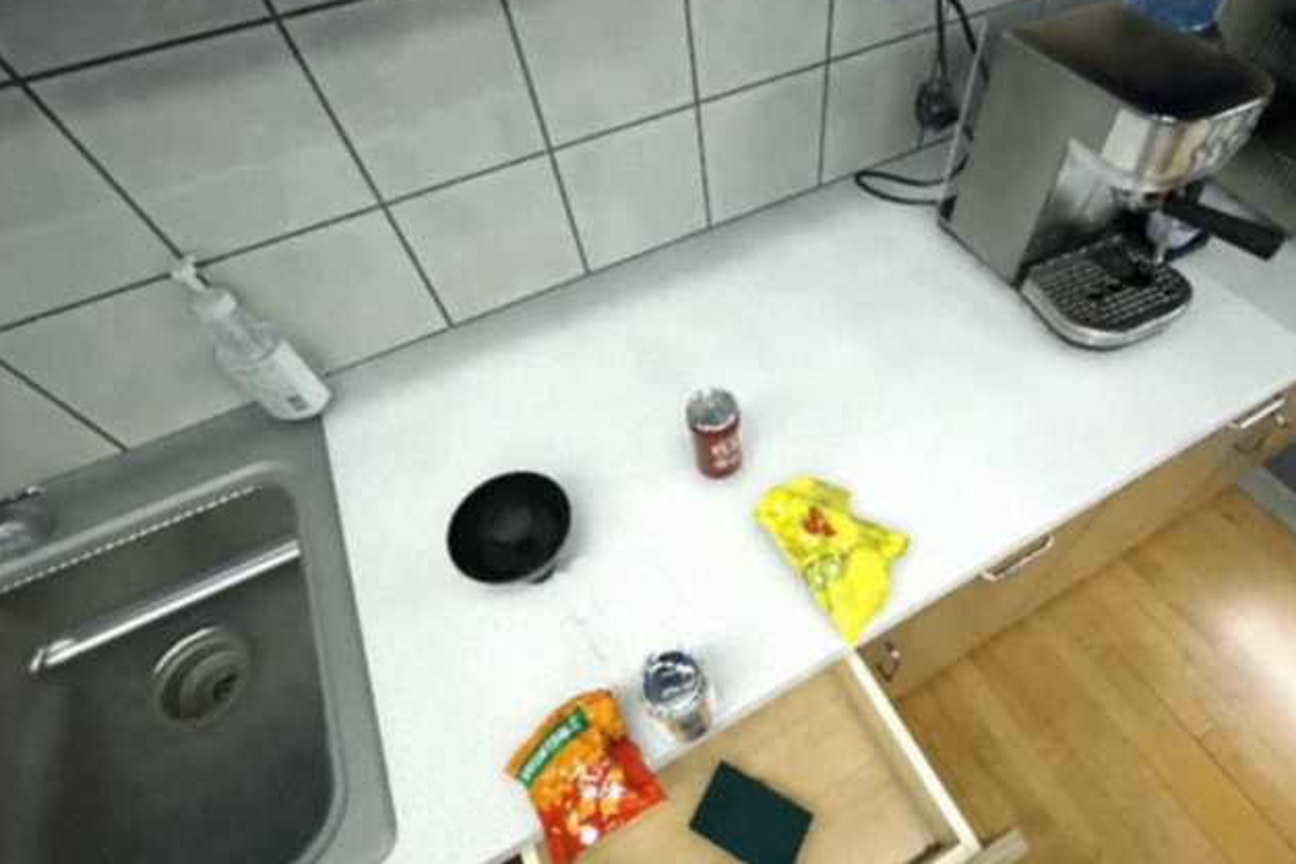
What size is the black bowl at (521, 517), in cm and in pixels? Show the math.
Actual span ~ 12.5 cm
Edges: (448, 528), (570, 528)
Apparent span = 570 - 448 = 122 px
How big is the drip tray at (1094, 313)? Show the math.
Actual span ~ 18.9 cm
Edges: (1042, 321), (1178, 270)
Apparent span = sqrt((1178 - 1042)**2 + (321 - 270)**2) = 145 px
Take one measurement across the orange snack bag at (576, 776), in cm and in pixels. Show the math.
Actual span ~ 10.6 cm
Edges: (545, 719), (607, 832)
Apparent span = sqrt((607 - 545)**2 + (832 - 719)**2) = 129 px
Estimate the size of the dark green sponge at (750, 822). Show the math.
Actual span ~ 11.0 cm
Edges: (702, 793), (799, 852)
Apparent span = sqrt((799 - 702)**2 + (852 - 793)**2) = 114 px
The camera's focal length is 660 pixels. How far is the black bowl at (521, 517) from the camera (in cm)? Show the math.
Distance from the camera = focal length * actual span / apparent span = 660 * 12.5 / 122 = 67.6 cm
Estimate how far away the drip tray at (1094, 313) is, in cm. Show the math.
Distance from the camera = focal length * actual span / apparent span = 660 * 18.9 / 145 = 86.0 cm
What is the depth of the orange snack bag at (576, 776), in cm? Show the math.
Distance from the camera = focal length * actual span / apparent span = 660 * 10.6 / 129 = 54.2 cm
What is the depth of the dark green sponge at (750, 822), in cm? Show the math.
Distance from the camera = focal length * actual span / apparent span = 660 * 11.0 / 114 = 63.7 cm
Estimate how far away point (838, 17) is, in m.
0.875
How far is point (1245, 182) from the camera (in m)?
0.979
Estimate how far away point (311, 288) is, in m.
0.784
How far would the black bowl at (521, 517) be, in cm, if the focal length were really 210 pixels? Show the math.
Distance from the camera = focal length * actual span / apparent span = 210 * 12.5 / 122 = 21.5 cm
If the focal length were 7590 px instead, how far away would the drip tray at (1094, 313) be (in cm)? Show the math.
Distance from the camera = focal length * actual span / apparent span = 7590 * 18.9 / 145 = 989.3 cm
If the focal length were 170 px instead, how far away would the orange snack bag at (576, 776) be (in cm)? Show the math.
Distance from the camera = focal length * actual span / apparent span = 170 * 10.6 / 129 = 14.0 cm
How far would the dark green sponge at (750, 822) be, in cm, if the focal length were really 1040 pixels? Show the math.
Distance from the camera = focal length * actual span / apparent span = 1040 * 11.0 / 114 = 100.4 cm
